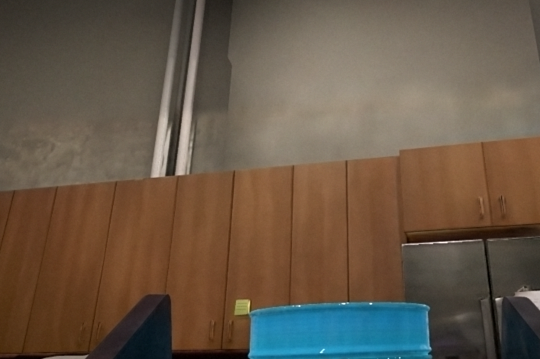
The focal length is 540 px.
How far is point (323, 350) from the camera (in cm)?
18.3
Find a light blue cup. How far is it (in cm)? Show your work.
Pixel: (354, 332)
Opposite edges: (250, 334), (428, 327)
Size in pixels = sqrt((428 - 250)^2 + (334 - 327)^2) = 178 px
Real size ≈ 6.7 cm
Depth = focal length * real size / size in pixels = 540 * 6.7 / 178 = 20.3 cm
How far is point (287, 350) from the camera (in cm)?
18.7
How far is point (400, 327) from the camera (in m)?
0.19
